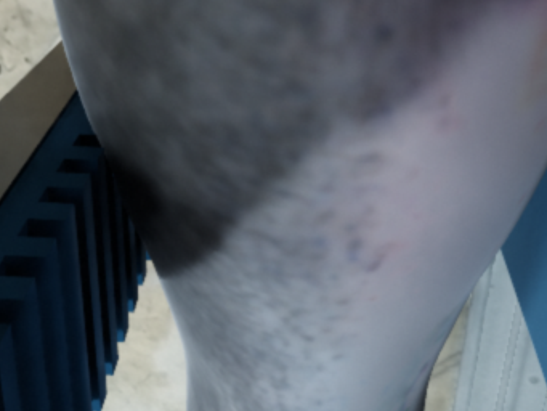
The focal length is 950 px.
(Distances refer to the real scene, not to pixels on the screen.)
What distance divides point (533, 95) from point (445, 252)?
0.012 metres

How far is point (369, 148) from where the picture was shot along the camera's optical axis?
49 millimetres

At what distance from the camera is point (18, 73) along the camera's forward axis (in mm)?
220

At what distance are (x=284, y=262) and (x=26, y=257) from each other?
0.016 m

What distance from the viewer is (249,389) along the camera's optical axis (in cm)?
7.3

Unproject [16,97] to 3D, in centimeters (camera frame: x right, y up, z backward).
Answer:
(-1.8, 0.7, -6.7)

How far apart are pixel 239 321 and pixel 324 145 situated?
20 millimetres

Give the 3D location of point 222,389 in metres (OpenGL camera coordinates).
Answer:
(-0.004, -0.015, -0.076)

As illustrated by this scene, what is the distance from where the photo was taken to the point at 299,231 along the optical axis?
0.055 m

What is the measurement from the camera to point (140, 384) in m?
0.270

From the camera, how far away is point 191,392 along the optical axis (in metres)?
0.085

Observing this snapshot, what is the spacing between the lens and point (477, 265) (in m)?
0.063

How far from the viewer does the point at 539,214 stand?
68mm

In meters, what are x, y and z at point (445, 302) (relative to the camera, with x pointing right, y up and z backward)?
(0.012, -0.007, -0.065)

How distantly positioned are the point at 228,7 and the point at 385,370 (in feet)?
0.112

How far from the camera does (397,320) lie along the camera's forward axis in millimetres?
63
